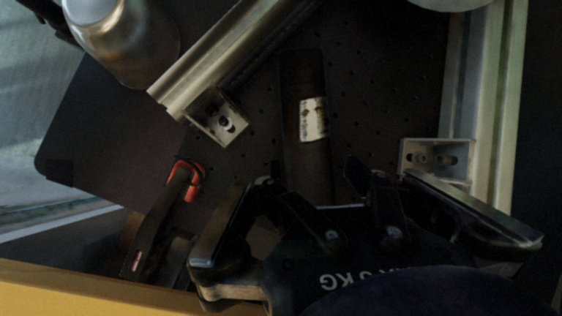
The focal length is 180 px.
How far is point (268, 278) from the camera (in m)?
0.064
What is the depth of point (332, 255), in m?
0.067
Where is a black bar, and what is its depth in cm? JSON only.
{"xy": [310, 165], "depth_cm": 16.0}
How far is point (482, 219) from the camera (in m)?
0.080
